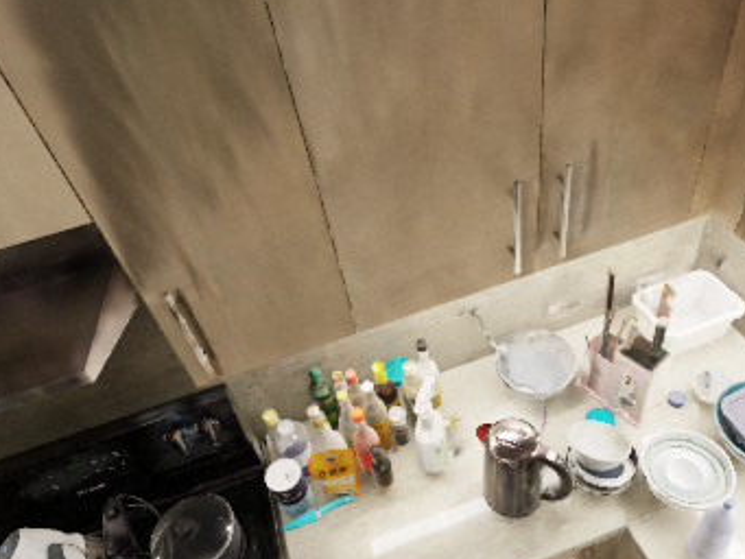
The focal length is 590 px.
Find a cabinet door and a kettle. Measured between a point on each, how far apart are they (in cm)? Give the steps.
Cabinet door: at (230, 265), depth ~ 94.8 cm
Kettle: at (525, 490), depth ~ 135.5 cm
Gap across the image ~ 73.7 cm
Depth gap = 135.5 - 94.8 = 40.7 cm
Distance = sqrt(gap across the image**2 + depth gap**2) = sqrt(73.7**2 + 40.7**2) = 84.2 cm
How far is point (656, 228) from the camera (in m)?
1.230
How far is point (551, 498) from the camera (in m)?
1.409
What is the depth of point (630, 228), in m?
1.203
